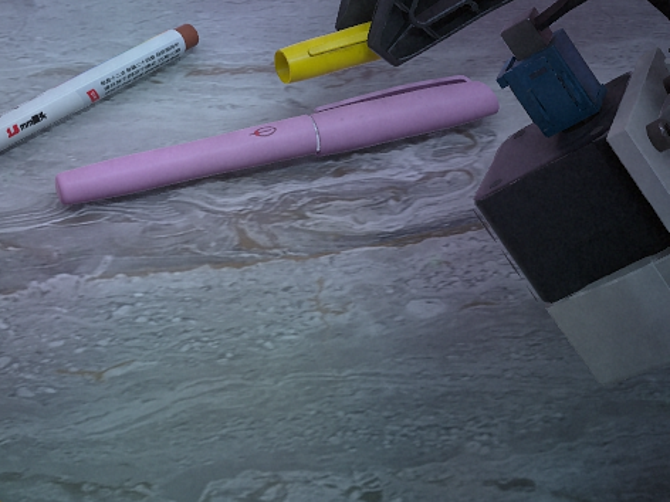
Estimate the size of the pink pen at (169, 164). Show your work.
True size ≈ 8.1 cm
Edges: (55, 190), (317, 132)
Size in the image = √((317 - 55)² + (190 - 132)²) = 268 px
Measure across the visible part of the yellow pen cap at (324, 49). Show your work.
True size ≈ 1.2 cm
Edges: (320, 35), (331, 73)
Size in the image = √((331 - 320)² + (73 - 35)²) = 40 px
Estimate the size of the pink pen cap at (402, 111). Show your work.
True size ≈ 5.7 cm
Edges: (317, 131), (492, 91)
Size in the image = √((492 - 317)² + (131 - 91)²) = 180 px
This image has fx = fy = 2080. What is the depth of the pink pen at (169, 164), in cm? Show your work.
Depth = focal length × true size / size in the image = 2080 × 8.1 / 268 = 62.9 cm
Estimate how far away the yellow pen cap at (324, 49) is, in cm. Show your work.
Depth = focal length × true size / size in the image = 2080 × 1.2 / 40 = 62.4 cm
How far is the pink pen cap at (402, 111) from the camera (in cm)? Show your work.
Depth = focal length × true size / size in the image = 2080 × 5.7 / 180 = 65.9 cm
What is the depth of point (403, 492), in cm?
48.3
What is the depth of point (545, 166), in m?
0.374
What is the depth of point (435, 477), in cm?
48.8
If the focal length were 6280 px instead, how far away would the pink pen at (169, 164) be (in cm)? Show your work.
Depth = focal length × true size / size in the image = 6280 × 8.1 / 268 = 189.8 cm
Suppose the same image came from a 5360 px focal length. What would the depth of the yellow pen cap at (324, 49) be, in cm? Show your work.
Depth = focal length × true size / size in the image = 5360 × 1.2 / 40 = 160.8 cm
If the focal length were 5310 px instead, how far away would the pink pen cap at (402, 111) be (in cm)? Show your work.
Depth = focal length × true size / size in the image = 5310 × 5.7 / 180 = 168.2 cm
